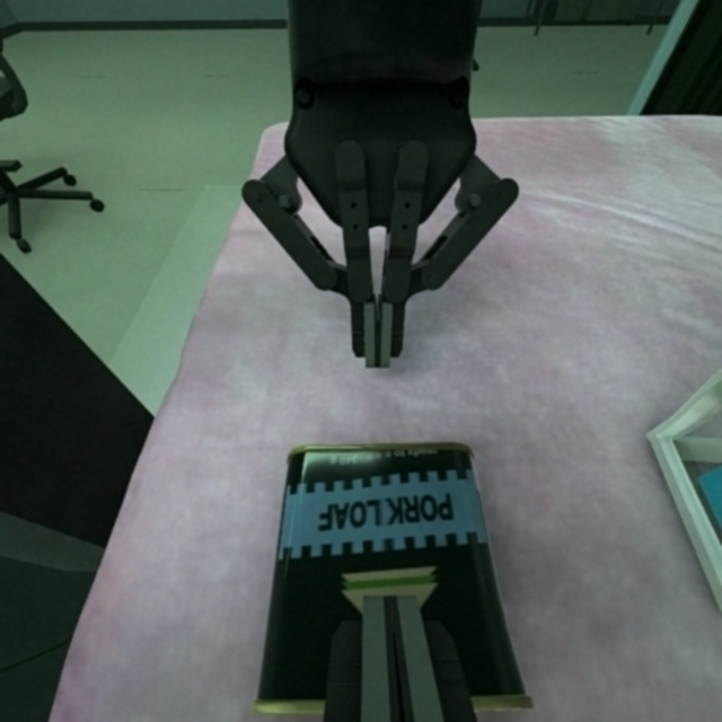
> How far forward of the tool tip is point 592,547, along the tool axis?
Close to 9.3cm.
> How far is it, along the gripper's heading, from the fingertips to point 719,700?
About 5.3cm along the axis.
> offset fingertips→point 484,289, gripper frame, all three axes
Go 9.7cm to the right, 10.2cm up and 23.2cm forward.
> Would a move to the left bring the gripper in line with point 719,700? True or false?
False
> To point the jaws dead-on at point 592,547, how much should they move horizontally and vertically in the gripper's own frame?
The alignment correction needed for point 592,547 in the end effector's frame is 11.1cm to the right and 3.7cm down.
